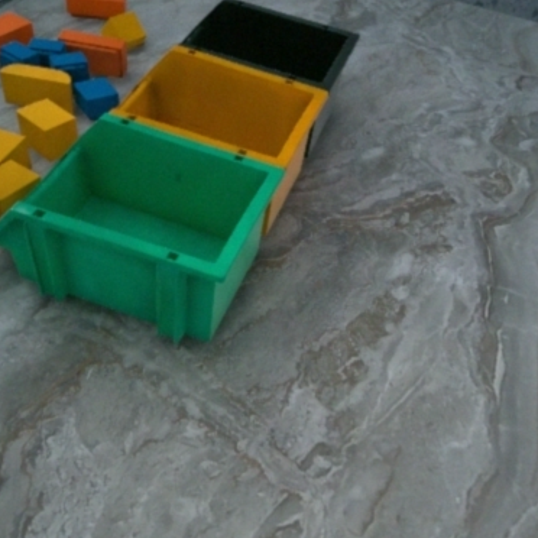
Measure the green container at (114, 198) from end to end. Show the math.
Real size ≈ 16.4 cm
Edge pixels: (35, 187), (251, 263)
Apparent size = √((251 − 35)² + (263 − 187)²) = 229 px
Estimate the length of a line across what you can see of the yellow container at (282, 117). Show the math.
Real size ≈ 15.3 cm
Edge pixels: (163, 58), (300, 169)
Apparent size = √((300 − 163)² + (169 − 58)²) = 176 px
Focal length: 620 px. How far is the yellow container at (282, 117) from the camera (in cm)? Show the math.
Depth = focal length × real size ÷ apparent size = 620 × 15.3 ÷ 176 = 53.9 cm
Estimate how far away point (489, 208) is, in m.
0.581
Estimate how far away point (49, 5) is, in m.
0.728
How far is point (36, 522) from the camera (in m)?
0.340
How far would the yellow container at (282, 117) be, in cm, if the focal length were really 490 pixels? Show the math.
Depth = focal length × real size ÷ apparent size = 490 × 15.3 ÷ 176 = 42.6 cm
